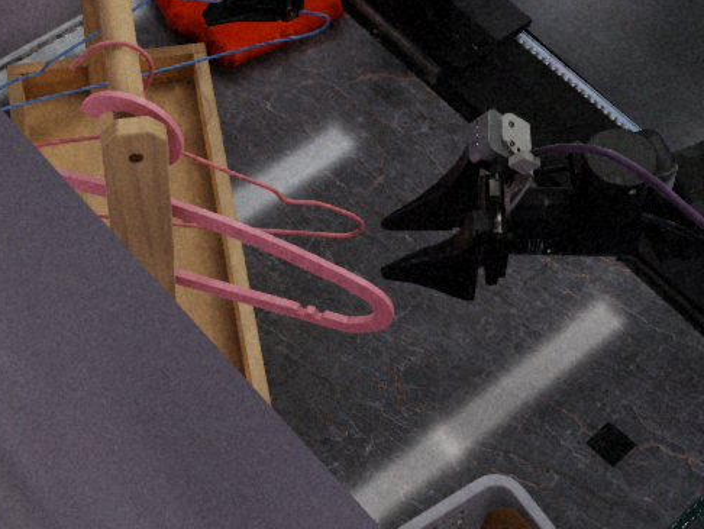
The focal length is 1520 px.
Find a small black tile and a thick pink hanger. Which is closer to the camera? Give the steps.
Small black tile: at (613, 445), depth ≈ 155.9 cm
Thick pink hanger: at (378, 321), depth ≈ 119.3 cm
Comparison: 119.3 < 155.9
Closer: thick pink hanger
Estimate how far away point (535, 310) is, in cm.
165.7
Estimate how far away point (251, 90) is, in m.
1.841
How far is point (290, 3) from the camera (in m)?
1.647
